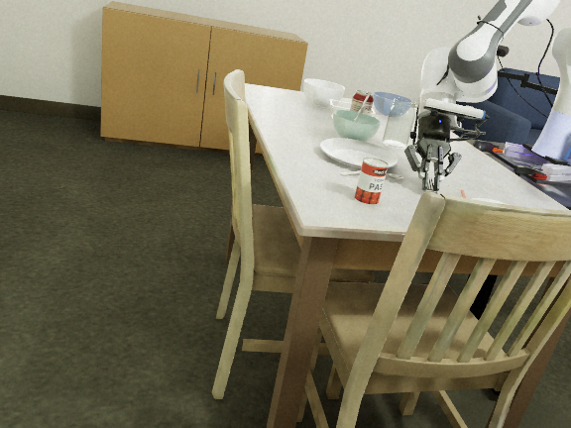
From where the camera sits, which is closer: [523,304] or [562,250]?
[562,250]

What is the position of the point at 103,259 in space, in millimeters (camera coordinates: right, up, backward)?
(-720, -179, -2099)

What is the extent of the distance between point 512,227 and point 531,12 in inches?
24.09

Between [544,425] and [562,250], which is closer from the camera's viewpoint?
[562,250]

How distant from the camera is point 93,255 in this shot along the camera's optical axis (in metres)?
2.115

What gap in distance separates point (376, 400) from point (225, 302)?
2.011 feet

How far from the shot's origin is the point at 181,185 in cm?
288.7

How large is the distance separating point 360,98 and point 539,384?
1209 millimetres

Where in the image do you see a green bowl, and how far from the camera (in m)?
(344, 125), 1.417 m

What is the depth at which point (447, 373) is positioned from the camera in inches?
39.27

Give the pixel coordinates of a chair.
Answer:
(270, 263)

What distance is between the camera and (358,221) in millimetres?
973

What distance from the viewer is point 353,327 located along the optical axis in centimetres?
116.3

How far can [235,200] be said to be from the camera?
1.391m

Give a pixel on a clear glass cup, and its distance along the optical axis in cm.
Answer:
[406, 113], 145.5 cm

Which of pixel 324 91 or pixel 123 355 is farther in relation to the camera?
pixel 324 91

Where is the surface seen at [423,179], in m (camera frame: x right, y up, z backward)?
(0.319, 0.079, -1.166)

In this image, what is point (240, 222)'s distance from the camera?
1295 mm

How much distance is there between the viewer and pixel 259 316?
1907mm

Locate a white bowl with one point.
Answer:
[313,87]

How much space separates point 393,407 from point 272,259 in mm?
640

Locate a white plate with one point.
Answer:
(354, 154)
